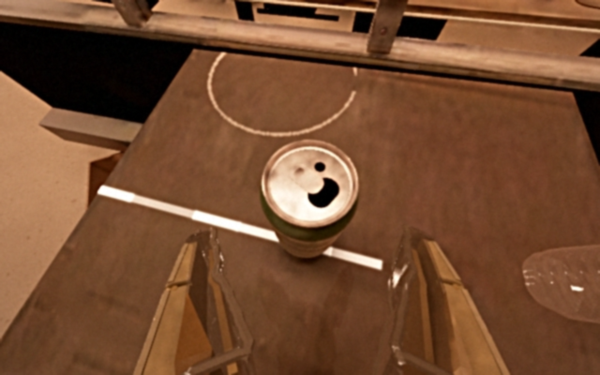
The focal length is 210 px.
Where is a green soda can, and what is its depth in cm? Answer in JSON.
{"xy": [322, 209], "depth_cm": 12.2}
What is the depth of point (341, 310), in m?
0.205
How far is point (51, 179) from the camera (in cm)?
117.1
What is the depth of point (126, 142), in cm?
76.4
